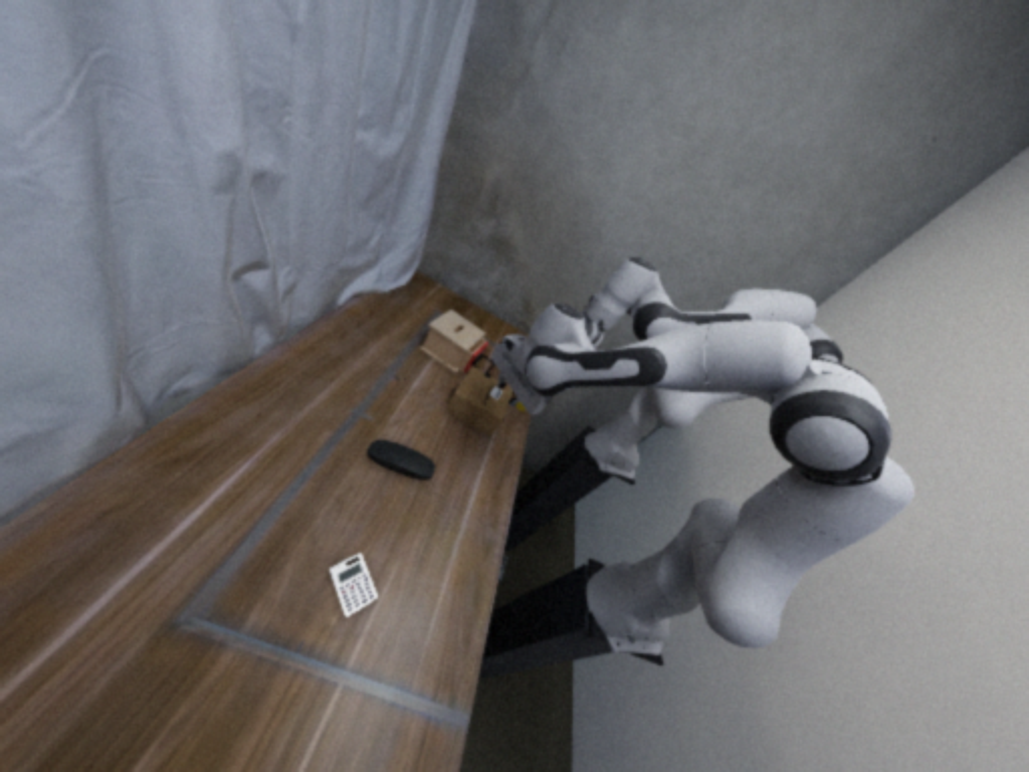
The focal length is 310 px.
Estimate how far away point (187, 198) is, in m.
0.438
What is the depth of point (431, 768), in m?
0.466
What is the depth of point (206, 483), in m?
0.560
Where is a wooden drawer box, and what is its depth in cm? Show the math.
Position in the image: (459, 340)
Edges: (446, 367), (474, 325)
Size in pixels = sqrt((474 - 446)^2 + (367 - 325)^2) = 50 px
Real size: about 17.6 cm
Distance = focal length * real size / size in pixels = 310 * 17.6 / 50 = 109.1 cm
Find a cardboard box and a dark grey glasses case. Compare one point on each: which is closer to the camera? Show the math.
Cardboard box: at (471, 403), depth: about 89.2 cm
Dark grey glasses case: at (392, 459), depth: about 71.8 cm
Depths: 71.8 < 89.2
Closer: dark grey glasses case
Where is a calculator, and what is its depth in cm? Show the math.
Position in the image: (350, 598)
Edges: (344, 561), (362, 607)
Size in pixels = sqrt((362 - 344)^2 + (607 - 561)^2) = 49 px
Real size: about 8.4 cm
Distance = focal length * real size / size in pixels = 310 * 8.4 / 49 = 53.1 cm
